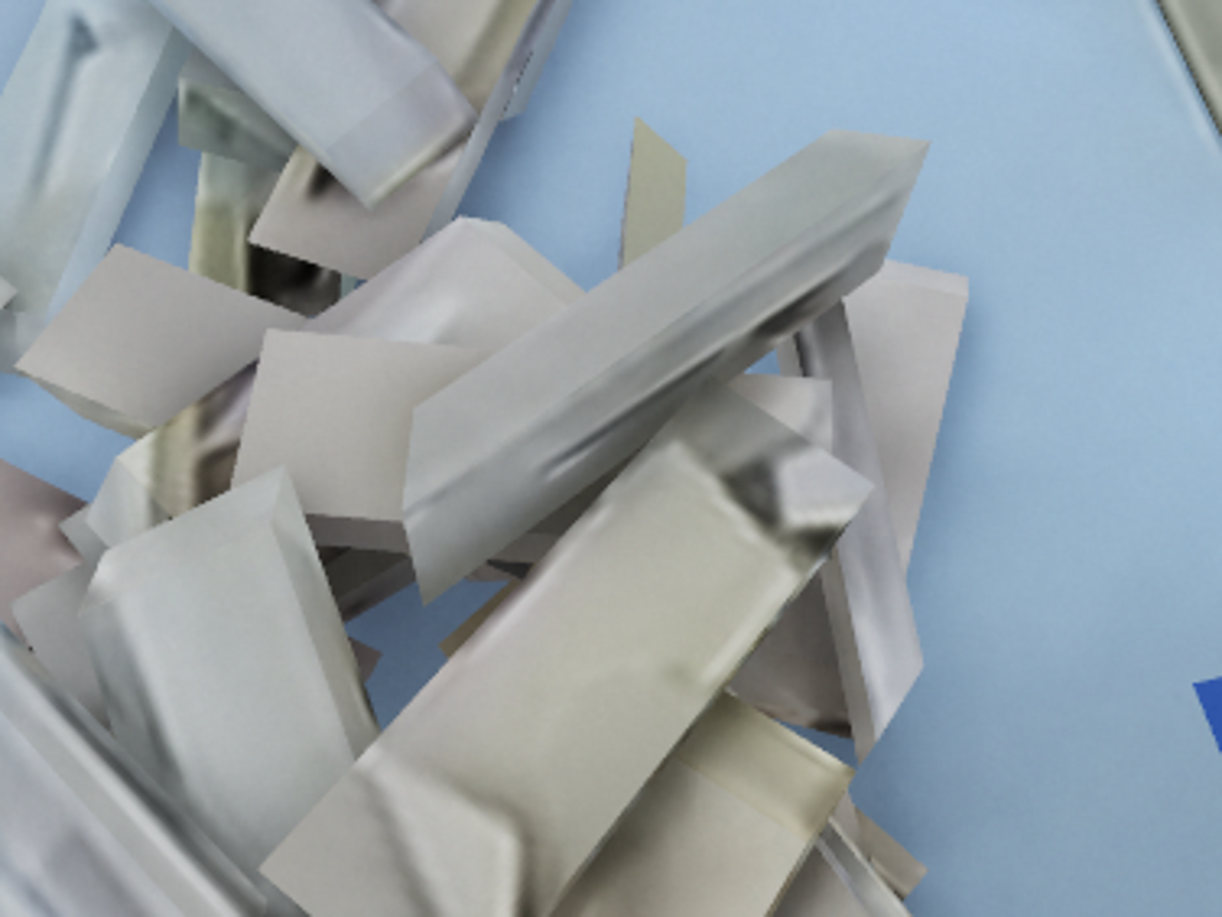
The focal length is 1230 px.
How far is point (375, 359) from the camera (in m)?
0.191
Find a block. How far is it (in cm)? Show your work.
Position in the image: (651, 616)
Edge pixels: (491, 614), (665, 763)
Apparent size = √((665 − 491)² + (763 − 614)²) = 229 px
Physical size ≈ 3.0 cm
Distance = focal length × physical size / apparent size = 1230 × 3.0 / 229 = 16.1 cm
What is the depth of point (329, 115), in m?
0.236
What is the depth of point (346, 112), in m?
0.236
